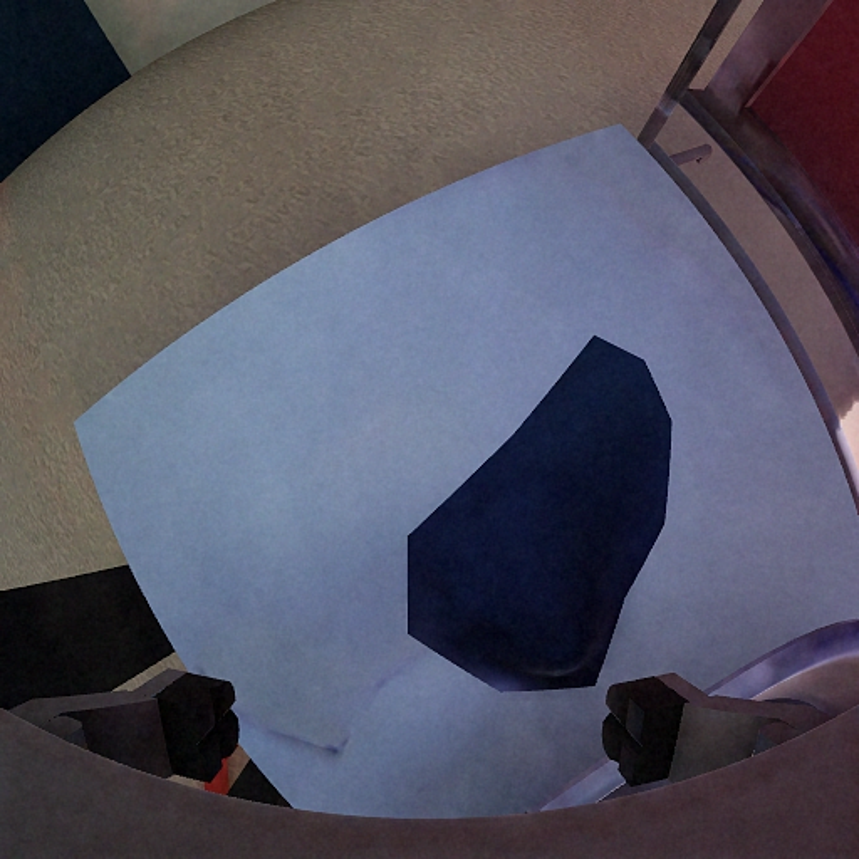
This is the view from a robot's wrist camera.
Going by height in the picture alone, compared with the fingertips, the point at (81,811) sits lower.
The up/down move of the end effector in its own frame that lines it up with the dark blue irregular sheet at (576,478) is 54mm up.
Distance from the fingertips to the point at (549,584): 145mm.
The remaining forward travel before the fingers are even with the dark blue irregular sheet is 151mm.
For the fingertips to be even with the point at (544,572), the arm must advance 134mm.
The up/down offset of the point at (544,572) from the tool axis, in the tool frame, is 6mm up.
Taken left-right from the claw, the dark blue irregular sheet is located 85mm to the right.
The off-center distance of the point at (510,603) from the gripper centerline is 45mm to the right.
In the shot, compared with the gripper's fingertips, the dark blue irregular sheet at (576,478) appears higher.
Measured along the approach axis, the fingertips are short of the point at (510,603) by 134mm.
